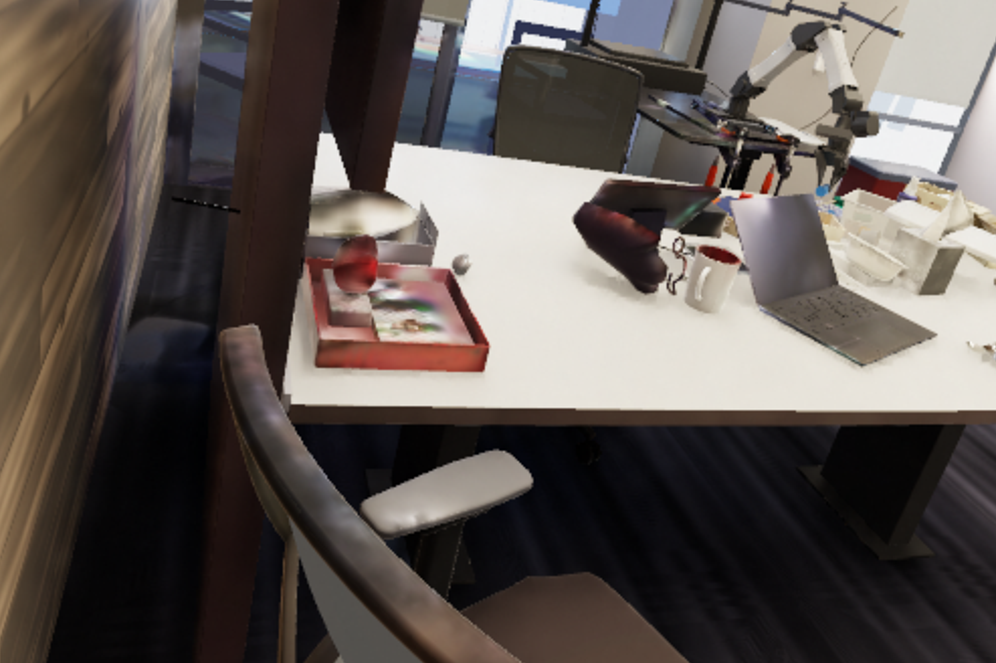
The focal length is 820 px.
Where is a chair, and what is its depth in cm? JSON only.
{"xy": [582, 623], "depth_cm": 111.9}
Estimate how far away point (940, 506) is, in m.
2.51
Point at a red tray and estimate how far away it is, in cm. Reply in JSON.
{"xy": [372, 354], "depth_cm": 111.2}
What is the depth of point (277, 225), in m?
0.95
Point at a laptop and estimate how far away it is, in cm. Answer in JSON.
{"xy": [843, 314], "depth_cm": 168.1}
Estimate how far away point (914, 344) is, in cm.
161.6
